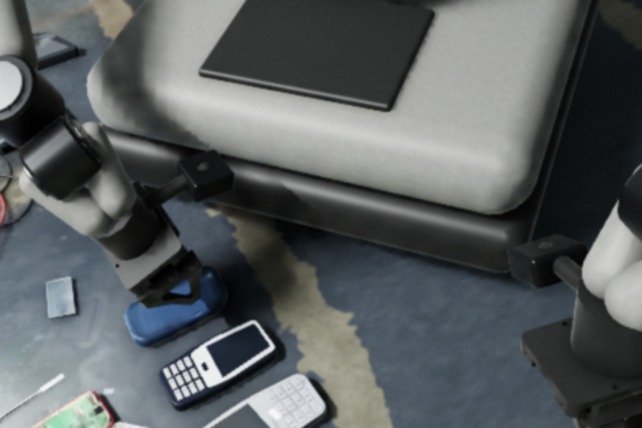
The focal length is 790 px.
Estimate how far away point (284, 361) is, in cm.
80.8
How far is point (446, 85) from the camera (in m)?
0.740
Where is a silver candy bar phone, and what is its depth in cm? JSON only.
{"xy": [293, 395], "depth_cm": 76.5}
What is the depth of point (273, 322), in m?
0.838
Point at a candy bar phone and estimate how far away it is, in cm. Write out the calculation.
Pixel: (210, 370)
Endpoints: (164, 391), (271, 337)
Size in the image = √((271 − 164)² + (391 − 337)²) = 120 px
Actual size ≈ 12.0 cm
Distance = focal length × actual size ÷ size in the image = 790 × 12.0 ÷ 120 = 79.0 cm
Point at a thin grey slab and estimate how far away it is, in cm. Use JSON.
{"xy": [56, 303], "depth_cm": 88.2}
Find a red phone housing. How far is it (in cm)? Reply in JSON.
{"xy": [86, 417], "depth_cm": 78.7}
